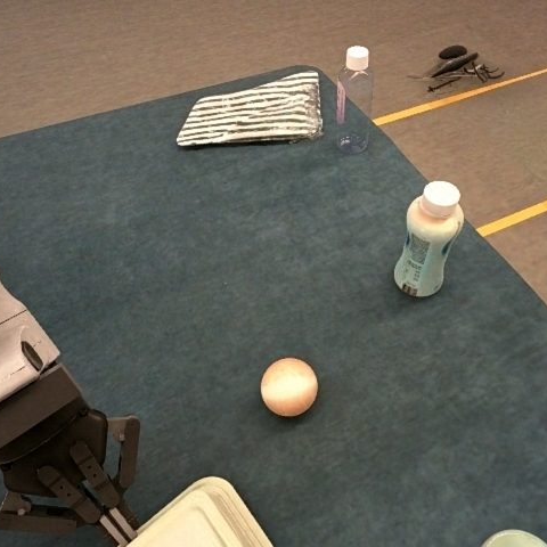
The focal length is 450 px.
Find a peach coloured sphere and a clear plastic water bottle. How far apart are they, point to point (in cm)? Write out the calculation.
Peach coloured sphere: pixel (280, 396), depth ≈ 47.9 cm
Clear plastic water bottle: pixel (354, 127), depth ≈ 76.5 cm
Difference across the image ≈ 39.3 cm
Depth difference = 76.5 - 47.9 = 28.6 cm
Straight-line distance = sqrt(difference across the image^2 + depth difference^2) = sqrt(39.3^2 + 28.6^2) = 48.6 cm
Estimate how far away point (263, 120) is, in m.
0.845
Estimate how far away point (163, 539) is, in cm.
39.2
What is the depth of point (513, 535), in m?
0.389
